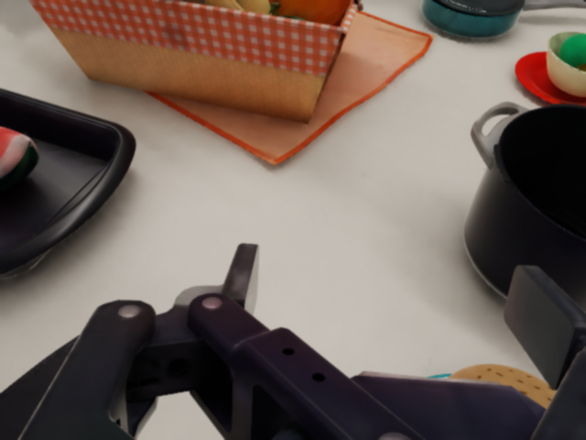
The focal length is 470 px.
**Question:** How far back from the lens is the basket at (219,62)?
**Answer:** 0.379 m

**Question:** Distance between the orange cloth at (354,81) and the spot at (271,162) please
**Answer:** 0.152 m

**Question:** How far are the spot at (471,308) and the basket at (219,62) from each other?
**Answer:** 0.265 m

